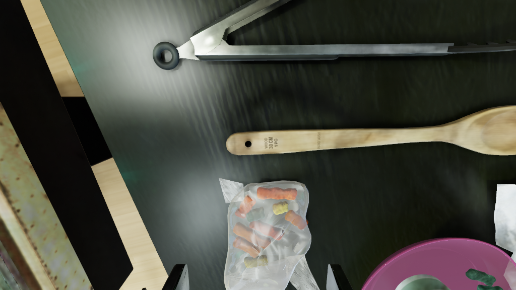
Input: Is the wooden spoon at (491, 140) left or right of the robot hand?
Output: right
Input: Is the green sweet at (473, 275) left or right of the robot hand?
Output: right
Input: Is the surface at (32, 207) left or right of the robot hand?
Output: left
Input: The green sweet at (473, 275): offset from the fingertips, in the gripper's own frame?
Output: 24.3 centimetres to the right / 8.5 centimetres down / 7.5 centimetres forward
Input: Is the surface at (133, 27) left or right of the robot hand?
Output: left
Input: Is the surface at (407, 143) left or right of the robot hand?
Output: right
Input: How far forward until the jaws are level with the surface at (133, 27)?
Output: about 7.7 centimetres
